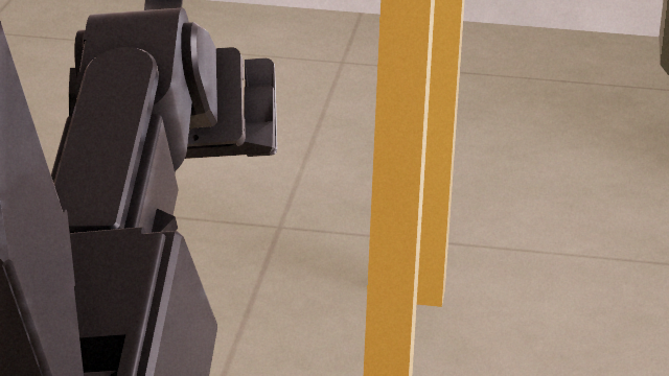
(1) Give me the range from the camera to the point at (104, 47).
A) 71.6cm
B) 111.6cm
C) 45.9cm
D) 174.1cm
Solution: B) 111.6cm
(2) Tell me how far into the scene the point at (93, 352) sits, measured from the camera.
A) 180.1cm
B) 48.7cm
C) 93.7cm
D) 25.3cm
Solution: C) 93.7cm
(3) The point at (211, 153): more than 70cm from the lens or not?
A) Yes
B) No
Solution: A) Yes
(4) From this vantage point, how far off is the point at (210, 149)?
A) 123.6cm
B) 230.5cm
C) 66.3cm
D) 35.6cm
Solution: A) 123.6cm
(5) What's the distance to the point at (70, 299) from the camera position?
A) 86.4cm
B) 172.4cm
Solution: A) 86.4cm
